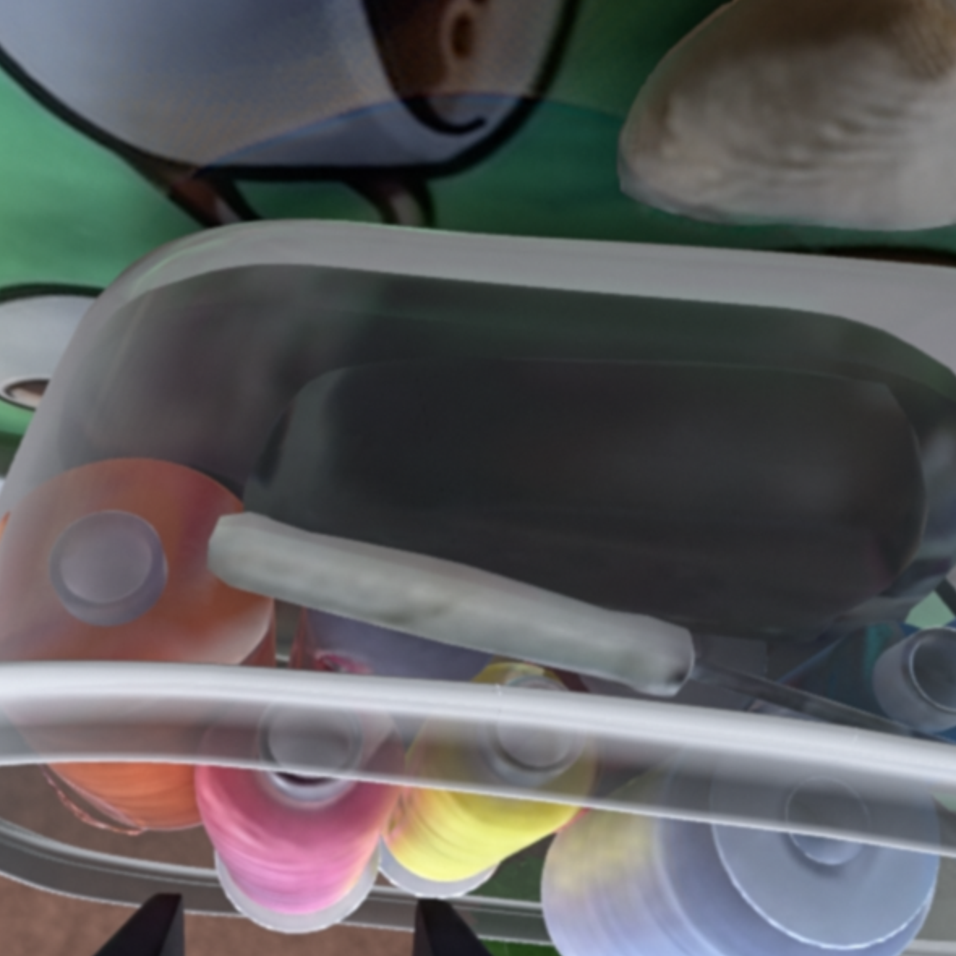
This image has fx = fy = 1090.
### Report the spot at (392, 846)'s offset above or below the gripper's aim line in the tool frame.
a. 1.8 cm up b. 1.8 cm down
b. 1.8 cm down

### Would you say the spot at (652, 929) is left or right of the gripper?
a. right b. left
a. right

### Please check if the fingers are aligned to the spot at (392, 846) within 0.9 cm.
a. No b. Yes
a. No

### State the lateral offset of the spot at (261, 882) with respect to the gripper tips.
0.5 cm left

